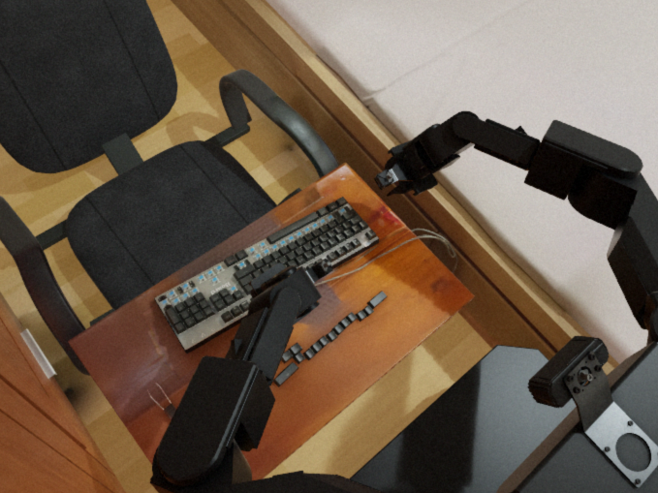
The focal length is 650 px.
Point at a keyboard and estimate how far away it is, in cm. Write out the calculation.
Position in the image: (230, 303)
Edge pixels: (170, 326), (361, 217)
Apparent span = √((361 − 170)² + (326 − 217)²) = 220 px
True span ≈ 43.4 cm
Distance from the camera = focal length × true span ÷ apparent span = 650 × 43.4 ÷ 220 = 128.2 cm
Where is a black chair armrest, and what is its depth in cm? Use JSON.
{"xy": [235, 92], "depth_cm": 168.9}
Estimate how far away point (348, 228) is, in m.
1.34
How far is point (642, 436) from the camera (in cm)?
70.8
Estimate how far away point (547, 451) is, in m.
0.71
